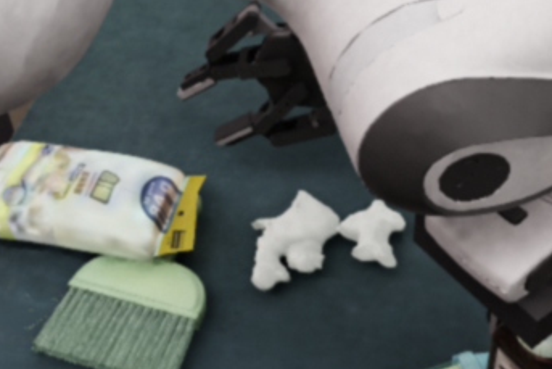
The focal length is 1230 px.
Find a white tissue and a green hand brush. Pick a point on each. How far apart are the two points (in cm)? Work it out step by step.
White tissue: pixel (313, 211), depth ≈ 105.9 cm
Green hand brush: pixel (140, 310), depth ≈ 101.3 cm
Gap in the image plane ≈ 16.3 cm
Depth gap = 105.9 - 101.3 = 4.6 cm
Total distance = √(gap in the image plane² + depth gap²) = √(16.3² + 4.6²) = 16.9 cm
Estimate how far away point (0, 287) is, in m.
1.05
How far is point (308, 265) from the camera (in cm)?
102.9
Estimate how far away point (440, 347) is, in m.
0.99
